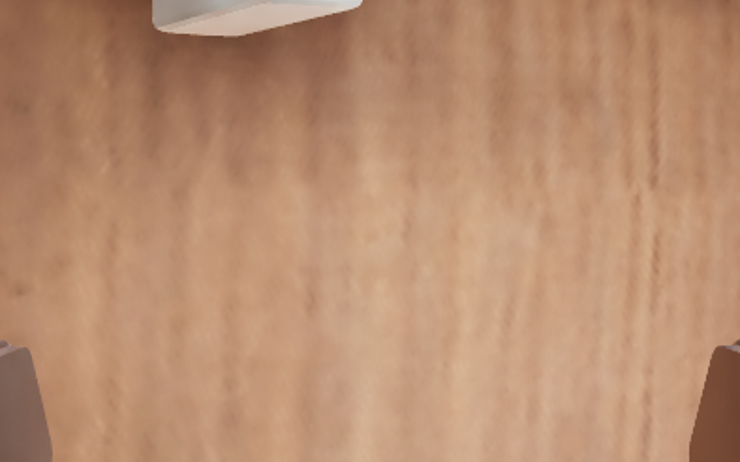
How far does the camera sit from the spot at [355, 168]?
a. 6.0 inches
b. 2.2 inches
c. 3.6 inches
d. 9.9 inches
a. 6.0 inches
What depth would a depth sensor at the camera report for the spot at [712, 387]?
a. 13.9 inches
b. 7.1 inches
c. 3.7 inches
c. 3.7 inches
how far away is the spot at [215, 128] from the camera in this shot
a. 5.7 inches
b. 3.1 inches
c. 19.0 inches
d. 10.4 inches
a. 5.7 inches
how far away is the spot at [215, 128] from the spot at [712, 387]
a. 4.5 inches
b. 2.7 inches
b. 2.7 inches
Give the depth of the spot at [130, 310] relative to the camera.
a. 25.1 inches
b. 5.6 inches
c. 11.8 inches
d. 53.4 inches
b. 5.6 inches
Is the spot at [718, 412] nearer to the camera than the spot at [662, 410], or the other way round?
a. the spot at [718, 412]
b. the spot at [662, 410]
a. the spot at [718, 412]
